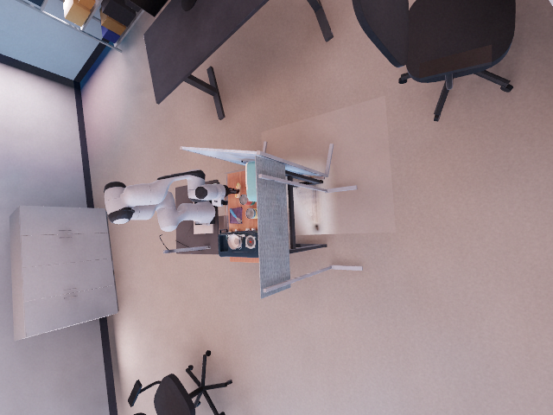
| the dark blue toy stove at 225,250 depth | 1.8 meters. |
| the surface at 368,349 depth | 2.0 meters. |
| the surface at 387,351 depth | 1.9 meters. |
